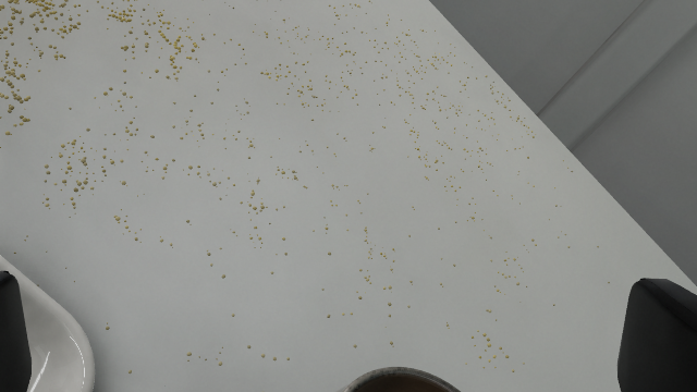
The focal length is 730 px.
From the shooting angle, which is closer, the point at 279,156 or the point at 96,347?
the point at 96,347

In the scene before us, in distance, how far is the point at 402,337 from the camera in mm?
344

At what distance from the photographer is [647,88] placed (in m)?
0.912

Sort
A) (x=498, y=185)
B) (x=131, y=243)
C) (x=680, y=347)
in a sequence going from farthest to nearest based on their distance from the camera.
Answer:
(x=498, y=185) → (x=131, y=243) → (x=680, y=347)

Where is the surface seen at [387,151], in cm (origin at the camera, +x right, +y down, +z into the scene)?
(2.3, -2.6, 43.0)

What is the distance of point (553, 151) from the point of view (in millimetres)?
529

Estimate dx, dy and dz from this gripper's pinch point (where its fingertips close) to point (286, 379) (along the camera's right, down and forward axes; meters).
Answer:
(-0.022, 0.054, 0.175)

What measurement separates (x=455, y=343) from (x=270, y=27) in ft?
0.733

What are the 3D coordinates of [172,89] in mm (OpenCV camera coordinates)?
(-90, -54, 373)

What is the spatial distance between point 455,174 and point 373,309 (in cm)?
13.5

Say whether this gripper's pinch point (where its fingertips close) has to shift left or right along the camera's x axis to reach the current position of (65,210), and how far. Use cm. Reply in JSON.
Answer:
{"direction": "left", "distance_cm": 11.2}

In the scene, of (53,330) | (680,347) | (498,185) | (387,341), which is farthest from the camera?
(498,185)

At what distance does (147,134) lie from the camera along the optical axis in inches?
13.59

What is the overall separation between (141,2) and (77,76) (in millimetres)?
78

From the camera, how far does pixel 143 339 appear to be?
0.912 feet

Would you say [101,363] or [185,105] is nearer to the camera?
[101,363]

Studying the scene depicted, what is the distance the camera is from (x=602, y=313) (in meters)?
0.434

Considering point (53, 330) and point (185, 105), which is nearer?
point (53, 330)

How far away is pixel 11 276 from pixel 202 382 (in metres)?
0.171

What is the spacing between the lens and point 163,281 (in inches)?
11.76

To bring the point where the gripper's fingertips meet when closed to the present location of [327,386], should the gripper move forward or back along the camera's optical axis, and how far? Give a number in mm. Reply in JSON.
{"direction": "forward", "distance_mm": 182}

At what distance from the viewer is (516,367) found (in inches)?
14.52

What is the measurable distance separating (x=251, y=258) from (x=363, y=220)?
0.248 ft

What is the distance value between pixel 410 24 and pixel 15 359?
463 millimetres

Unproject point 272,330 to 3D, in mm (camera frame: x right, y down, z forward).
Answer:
(-32, 57, 310)

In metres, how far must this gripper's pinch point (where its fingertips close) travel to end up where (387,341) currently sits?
0.220

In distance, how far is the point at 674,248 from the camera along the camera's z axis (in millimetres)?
946
